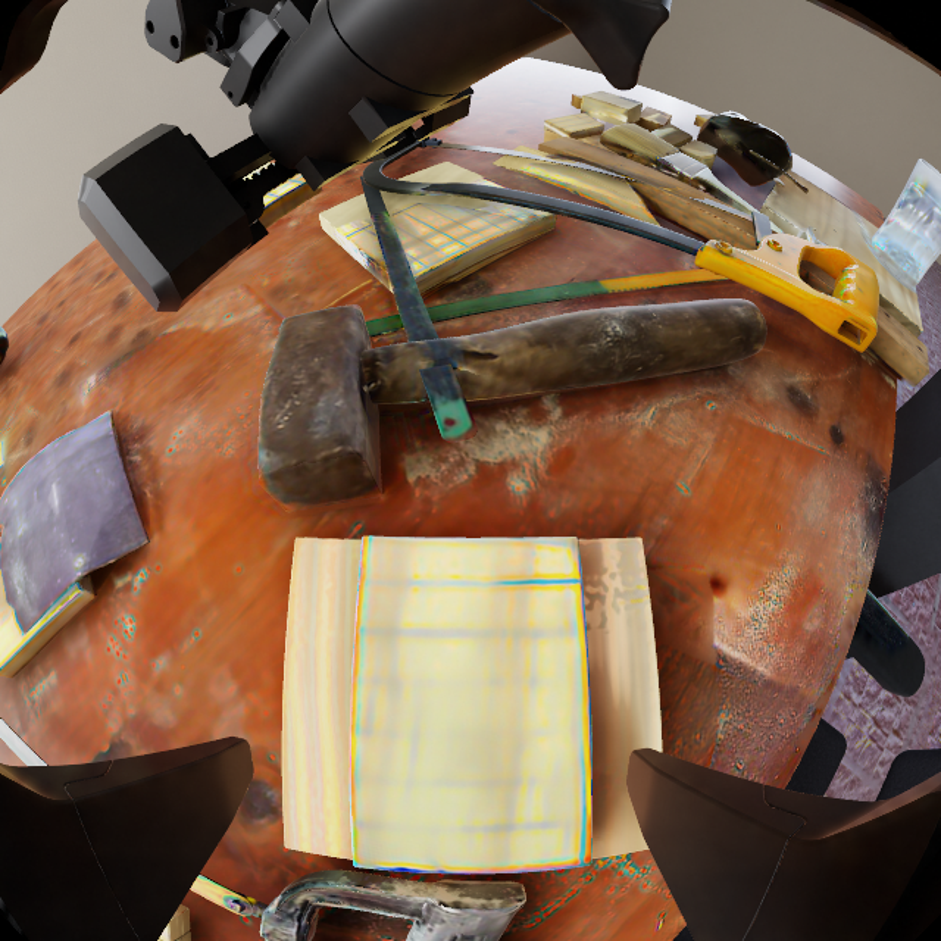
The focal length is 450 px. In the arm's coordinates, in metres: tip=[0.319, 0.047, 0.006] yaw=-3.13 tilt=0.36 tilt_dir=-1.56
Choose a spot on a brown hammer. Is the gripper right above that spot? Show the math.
Brown hammer: at (303, 396)
Where the gripper would land: (444, 754)
Offset right in the image ≈ -0.057 m
Offset up in the image ≈ 0.124 m
Image right, in the arm's axes = (cos(yaw), sin(yaw)) = (cos(-3.13), sin(-3.13)) = (-1.000, -0.012)
Image up, in the arm's axes = (-sin(yaw), cos(yaw)) = (0.012, -1.000)
Move = offset right · image right + offset up · image up = -0.057 · (-1.000, -0.012) + 0.124 · (0.012, -1.000) = (0.058, -0.123) m
Goal = tip + move = (0.319, 0.047) + (0.058, -0.123) = (0.377, -0.076) m
Length of the move = √(0.058² + (-0.123)²) = 0.136 m
Lined up (within 0.02 m)? 0.136 ≥ 0.02, so no
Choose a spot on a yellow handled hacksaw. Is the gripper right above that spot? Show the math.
Yellow handled hacksaw: at (782, 278)
Where the gripper would land: (444, 754)
Offset right in the image ≈ 0.194 m
Offset up in the image ≈ 0.215 m
Image right, in the arm's axes = (cos(yaw), sin(yaw)) = (cos(-3.13), sin(-3.13)) = (-1.000, -0.012)
Image up, in the arm's axes = (-sin(yaw), cos(yaw)) = (0.012, -1.000)
Move = offset right · image right + offset up · image up = 0.194 · (-1.000, -0.012) + 0.215 · (0.012, -1.000) = (-0.191, -0.217) m
Goal = tip + move = (0.319, 0.047) + (-0.191, -0.217) = (0.128, -0.170) m
Length of the move = √((-0.191)² + (-0.217)²) = 0.289 m
Lined up (within 0.02 m)? 0.289 ≥ 0.02, so no
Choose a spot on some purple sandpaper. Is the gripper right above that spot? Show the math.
Purple sandpaper: at (65, 488)
Where the gripper would land: (444, 754)
Offset right in the image ≈ -0.215 m
Offset up in the image ≈ 0.094 m
Image right, in the arm's axes = (cos(yaw), sin(yaw)) = (cos(-3.13), sin(-3.13)) = (-1.000, -0.012)
Image up, in the arm's axes = (-sin(yaw), cos(yaw)) = (0.012, -1.000)
Move = offset right · image right + offset up · image up = -0.215 · (-1.000, -0.012) + 0.094 · (0.012, -1.000) = (0.216, -0.091) m
Goal = tip + move = (0.319, 0.047) + (0.216, -0.091) = (0.535, -0.044) m
Length of the move = √(0.216² + (-0.091)²) = 0.234 m
Lined up (within 0.02 m)? 0.234 ≥ 0.02, so no
